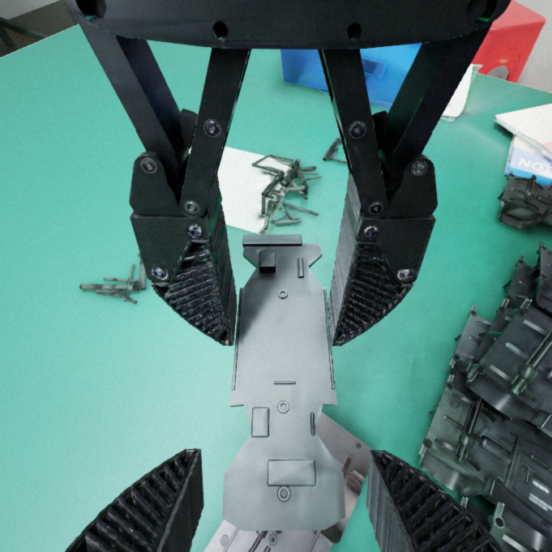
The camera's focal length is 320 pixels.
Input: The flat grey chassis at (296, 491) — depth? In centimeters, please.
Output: 12.6 cm
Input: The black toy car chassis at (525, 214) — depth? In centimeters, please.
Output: 37.8 cm
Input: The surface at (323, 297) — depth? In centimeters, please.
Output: 16.7 cm
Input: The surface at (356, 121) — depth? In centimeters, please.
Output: 8.0 cm
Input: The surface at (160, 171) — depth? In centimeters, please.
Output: 9.2 cm
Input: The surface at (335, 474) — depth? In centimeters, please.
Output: 12.8 cm
